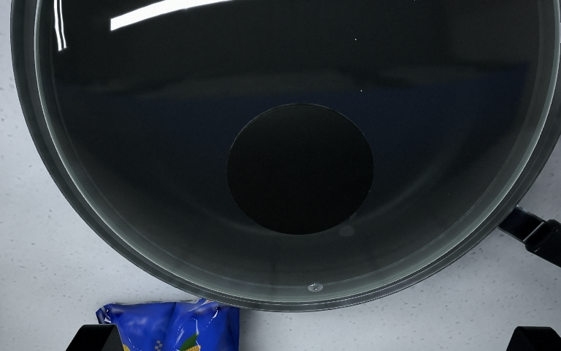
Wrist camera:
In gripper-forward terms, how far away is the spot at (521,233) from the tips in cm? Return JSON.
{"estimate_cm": 11.4}

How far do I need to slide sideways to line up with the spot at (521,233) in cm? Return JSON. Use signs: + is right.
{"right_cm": 14.5}

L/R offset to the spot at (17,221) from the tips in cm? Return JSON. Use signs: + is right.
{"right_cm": -23.0}

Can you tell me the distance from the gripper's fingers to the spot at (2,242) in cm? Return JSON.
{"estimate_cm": 32.8}

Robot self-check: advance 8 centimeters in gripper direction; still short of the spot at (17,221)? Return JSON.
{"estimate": true}

